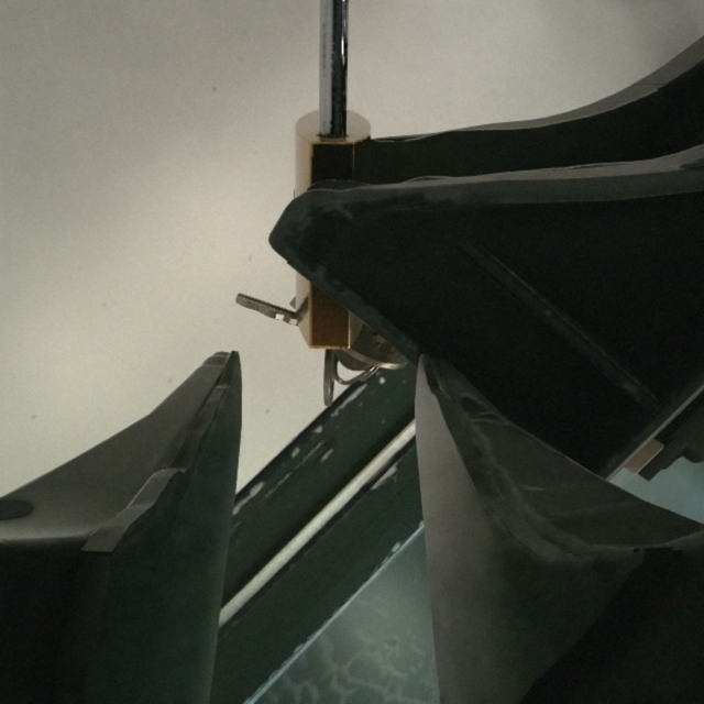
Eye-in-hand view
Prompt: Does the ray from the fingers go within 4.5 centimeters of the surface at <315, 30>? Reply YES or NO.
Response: NO

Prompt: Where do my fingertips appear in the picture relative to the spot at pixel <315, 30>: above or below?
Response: below

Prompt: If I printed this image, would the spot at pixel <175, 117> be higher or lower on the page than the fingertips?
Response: higher

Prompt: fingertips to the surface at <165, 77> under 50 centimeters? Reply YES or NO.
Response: YES

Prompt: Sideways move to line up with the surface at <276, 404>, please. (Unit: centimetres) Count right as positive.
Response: -3.5

